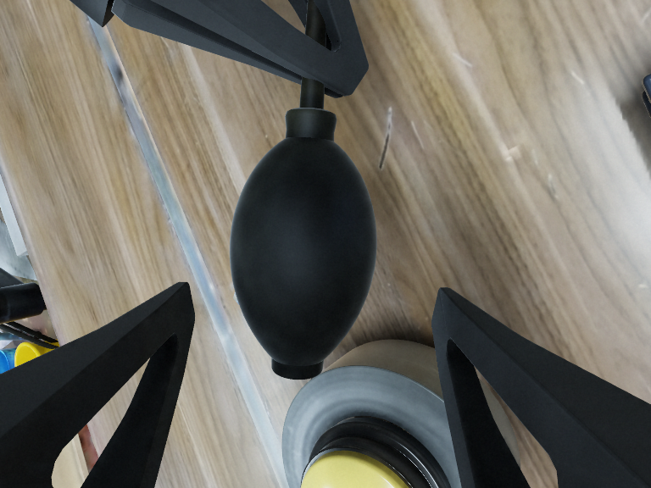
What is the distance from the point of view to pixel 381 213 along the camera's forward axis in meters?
0.273

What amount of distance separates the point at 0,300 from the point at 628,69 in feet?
2.096

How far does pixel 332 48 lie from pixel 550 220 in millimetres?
153

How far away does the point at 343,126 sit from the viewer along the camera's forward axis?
0.918 feet

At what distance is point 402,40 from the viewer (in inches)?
9.99

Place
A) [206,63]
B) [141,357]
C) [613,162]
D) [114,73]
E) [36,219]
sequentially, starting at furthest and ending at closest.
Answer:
[36,219] → [114,73] → [206,63] → [613,162] → [141,357]

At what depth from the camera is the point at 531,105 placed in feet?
0.732

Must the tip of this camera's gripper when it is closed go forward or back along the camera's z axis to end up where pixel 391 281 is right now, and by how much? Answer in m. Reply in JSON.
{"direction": "forward", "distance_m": 0.154}

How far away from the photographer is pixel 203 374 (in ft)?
1.235

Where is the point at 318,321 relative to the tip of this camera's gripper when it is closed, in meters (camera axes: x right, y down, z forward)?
(0.001, 0.009, 0.015)

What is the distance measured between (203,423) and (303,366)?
0.929 feet

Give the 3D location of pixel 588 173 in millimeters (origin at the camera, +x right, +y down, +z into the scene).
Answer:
(135, -36, 214)

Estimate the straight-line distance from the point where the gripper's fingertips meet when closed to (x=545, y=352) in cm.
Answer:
6.2

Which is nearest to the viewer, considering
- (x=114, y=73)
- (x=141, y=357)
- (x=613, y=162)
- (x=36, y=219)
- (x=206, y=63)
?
(x=141, y=357)

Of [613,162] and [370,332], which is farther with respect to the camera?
[370,332]

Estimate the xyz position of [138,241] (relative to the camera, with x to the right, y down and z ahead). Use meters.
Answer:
(-0.180, -0.002, 0.402)

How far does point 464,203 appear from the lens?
24.6 cm

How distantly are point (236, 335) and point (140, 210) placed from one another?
154 mm

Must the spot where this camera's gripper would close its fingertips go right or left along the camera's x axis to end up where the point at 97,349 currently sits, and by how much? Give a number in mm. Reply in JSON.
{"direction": "left", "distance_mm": 38}

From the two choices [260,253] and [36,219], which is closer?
[260,253]

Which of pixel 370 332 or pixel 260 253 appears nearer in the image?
pixel 260 253

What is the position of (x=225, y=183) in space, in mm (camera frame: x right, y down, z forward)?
(-81, -49, 338)

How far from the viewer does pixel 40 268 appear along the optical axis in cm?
50.0

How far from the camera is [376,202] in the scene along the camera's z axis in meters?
0.274

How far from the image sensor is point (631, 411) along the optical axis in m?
0.061

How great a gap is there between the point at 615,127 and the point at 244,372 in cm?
30.5

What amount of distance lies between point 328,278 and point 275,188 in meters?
0.033
